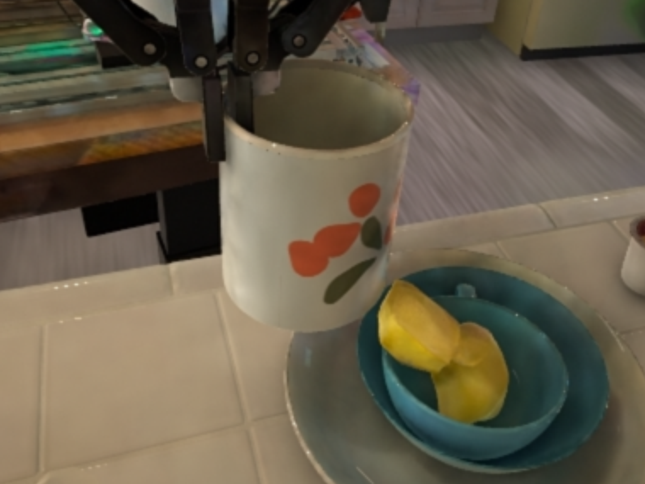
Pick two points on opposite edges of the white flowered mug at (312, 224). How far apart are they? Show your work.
Physical span ≈ 12.6 cm
Edge pixels: (307, 330), (320, 59)
Apparent span = sqrt((320 - 307)^2 + (330 - 59)^2) = 271 px
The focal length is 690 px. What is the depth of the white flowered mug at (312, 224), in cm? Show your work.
Depth = focal length * physical span / apparent span = 690 * 12.6 / 271 = 32.1 cm
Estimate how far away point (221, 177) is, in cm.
29.8
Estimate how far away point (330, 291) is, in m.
0.303
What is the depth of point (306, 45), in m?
0.269
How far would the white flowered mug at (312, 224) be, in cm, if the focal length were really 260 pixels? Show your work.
Depth = focal length * physical span / apparent span = 260 * 12.6 / 271 = 12.1 cm
